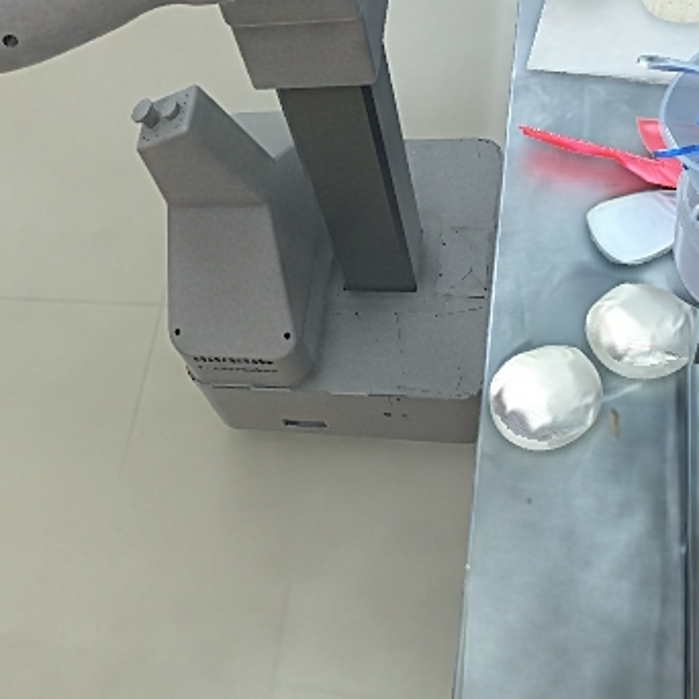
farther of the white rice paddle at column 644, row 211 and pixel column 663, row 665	white rice paddle at column 644, row 211
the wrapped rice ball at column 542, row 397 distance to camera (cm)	93.5
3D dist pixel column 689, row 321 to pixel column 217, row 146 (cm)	77.2
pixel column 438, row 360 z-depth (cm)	168.4
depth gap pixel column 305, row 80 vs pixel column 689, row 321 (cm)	29.9
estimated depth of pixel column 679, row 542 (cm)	91.2
